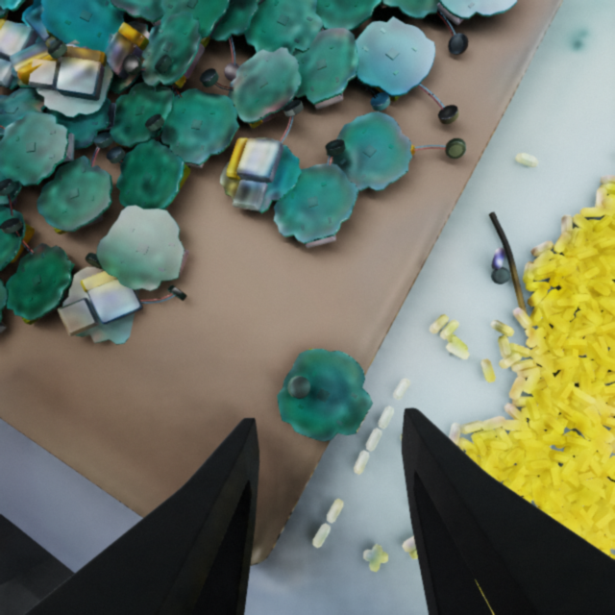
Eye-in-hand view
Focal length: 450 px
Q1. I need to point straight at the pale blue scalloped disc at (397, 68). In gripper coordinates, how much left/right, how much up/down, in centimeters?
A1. 2.1 centimetres to the right, 8.0 centimetres up

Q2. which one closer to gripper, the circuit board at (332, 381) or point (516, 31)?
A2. the circuit board at (332, 381)

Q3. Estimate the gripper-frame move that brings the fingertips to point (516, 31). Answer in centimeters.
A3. 6.0 centimetres to the right, 9.1 centimetres up, 8.6 centimetres forward

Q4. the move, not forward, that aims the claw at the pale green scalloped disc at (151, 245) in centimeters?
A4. 5.4 centimetres to the left, 3.3 centimetres up

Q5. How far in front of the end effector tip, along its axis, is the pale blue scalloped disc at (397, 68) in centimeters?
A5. 7.5 centimetres

